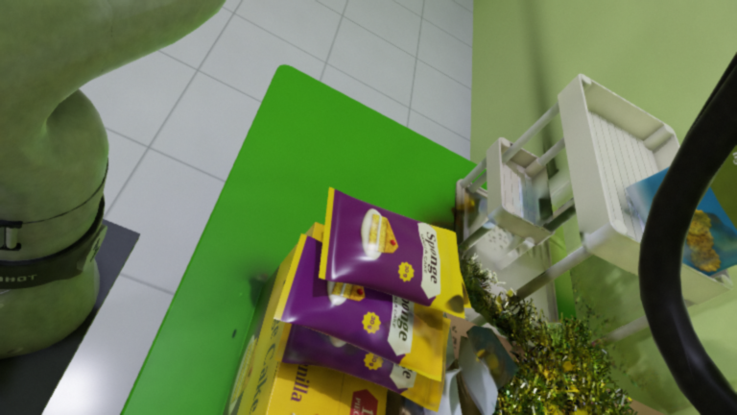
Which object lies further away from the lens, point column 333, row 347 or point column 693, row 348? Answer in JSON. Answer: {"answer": "point column 333, row 347"}
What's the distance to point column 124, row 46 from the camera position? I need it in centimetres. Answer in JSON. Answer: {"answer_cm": 27.7}
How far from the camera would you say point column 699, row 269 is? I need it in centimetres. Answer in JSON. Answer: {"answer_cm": 64.8}
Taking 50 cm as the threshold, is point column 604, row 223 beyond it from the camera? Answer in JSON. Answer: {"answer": true}
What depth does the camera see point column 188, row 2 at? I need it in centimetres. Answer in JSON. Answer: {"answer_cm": 30.2}
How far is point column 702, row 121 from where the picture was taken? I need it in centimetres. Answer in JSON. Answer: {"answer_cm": 24.9}
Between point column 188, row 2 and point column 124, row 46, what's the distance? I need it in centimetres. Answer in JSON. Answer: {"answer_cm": 4.8}
